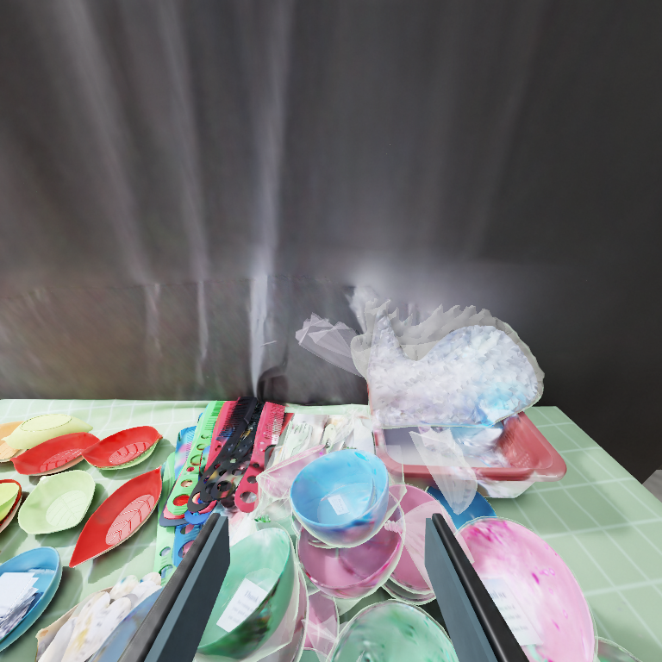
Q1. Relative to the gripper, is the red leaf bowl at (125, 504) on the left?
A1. yes

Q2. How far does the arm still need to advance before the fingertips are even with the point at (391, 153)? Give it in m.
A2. 0.238

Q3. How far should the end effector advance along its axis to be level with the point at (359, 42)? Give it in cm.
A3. 20.4

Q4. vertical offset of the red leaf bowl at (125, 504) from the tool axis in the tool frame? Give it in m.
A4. down by 0.185

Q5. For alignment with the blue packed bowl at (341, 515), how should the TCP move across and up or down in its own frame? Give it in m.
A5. right by 0.009, down by 0.051

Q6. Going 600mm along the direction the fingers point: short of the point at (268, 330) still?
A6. no

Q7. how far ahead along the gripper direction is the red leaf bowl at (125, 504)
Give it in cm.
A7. 22.6

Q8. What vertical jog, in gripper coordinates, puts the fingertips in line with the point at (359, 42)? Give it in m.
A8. up by 0.368

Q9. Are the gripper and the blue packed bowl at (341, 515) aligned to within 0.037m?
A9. no

